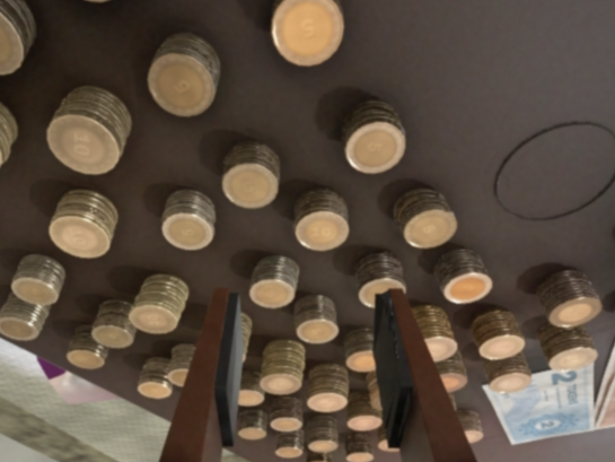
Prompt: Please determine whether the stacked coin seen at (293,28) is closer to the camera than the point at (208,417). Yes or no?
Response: no

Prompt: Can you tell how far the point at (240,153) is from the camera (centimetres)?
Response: Close to 20.7 cm.

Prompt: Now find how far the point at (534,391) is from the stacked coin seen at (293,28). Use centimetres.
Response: Roughly 34.6 cm.

